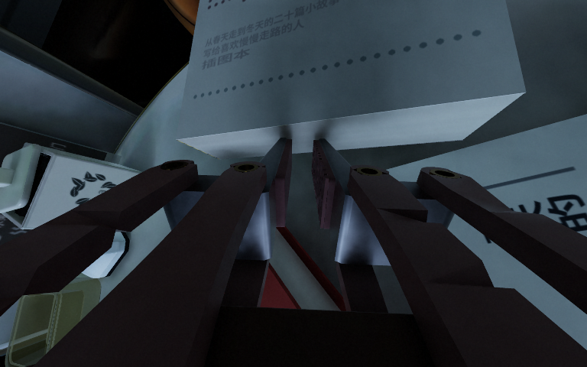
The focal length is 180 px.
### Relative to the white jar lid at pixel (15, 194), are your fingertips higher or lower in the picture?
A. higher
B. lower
A

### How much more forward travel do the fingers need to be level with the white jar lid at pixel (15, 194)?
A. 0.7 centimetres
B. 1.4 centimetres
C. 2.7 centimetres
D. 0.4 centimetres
C

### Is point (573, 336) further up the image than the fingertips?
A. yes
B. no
B

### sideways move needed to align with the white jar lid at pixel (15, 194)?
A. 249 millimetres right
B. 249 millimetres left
B

